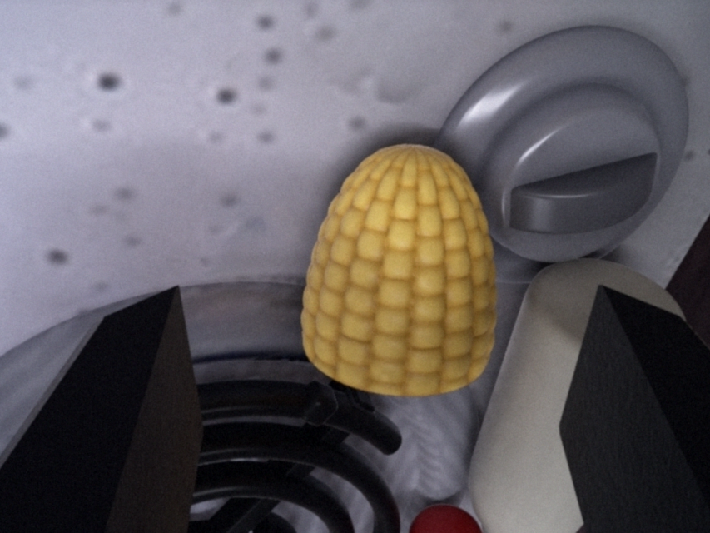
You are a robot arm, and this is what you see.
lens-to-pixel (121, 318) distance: 3.0in.
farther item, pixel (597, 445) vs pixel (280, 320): Pixel (280, 320).
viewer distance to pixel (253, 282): 5.7in.
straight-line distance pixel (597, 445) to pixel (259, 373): 3.4in.
